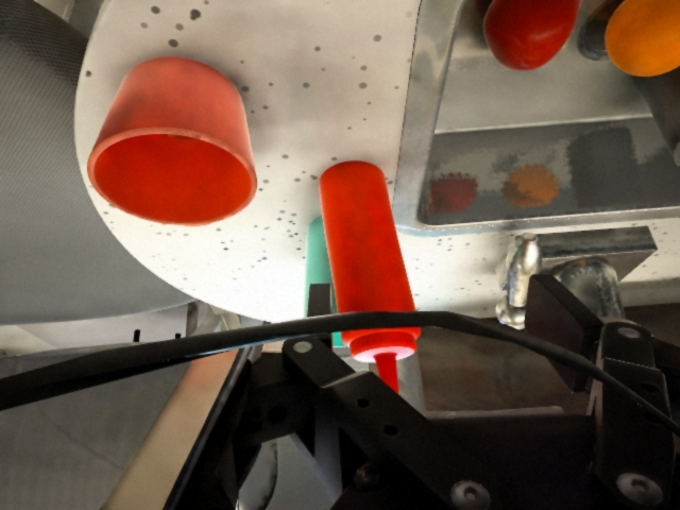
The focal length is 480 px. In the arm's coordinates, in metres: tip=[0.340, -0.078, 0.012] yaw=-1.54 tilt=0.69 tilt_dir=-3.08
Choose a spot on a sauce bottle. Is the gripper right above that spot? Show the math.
Sauce bottle: pixel (360, 269)
Where the gripper would land: (395, 115)
Offset right in the picture ≈ -0.020 m
Offset up in the picture ≈ -0.029 m
Picture right, in the arm's axes = (cos(yaw), sin(yaw)) = (cos(-1.54), sin(-1.54)) = (0.031, -1.000)
Picture up, in the arm's axes = (-sin(yaw), cos(yaw)) = (1.000, 0.031)
Move = offset right * picture right + offset up * picture up = -0.020 * (0.031, -1.000) + (-0.029) * (1.000, 0.031) = (-0.030, 0.019) m
New position = tip + move = (0.340, -0.078) + (-0.030, 0.019) = (0.310, -0.059) m
Distance to move = sqrt((-0.030)^2 + 0.019^2) = 0.036 m
Lined up (within 0.02 m)? 0.036 >= 0.02, so no
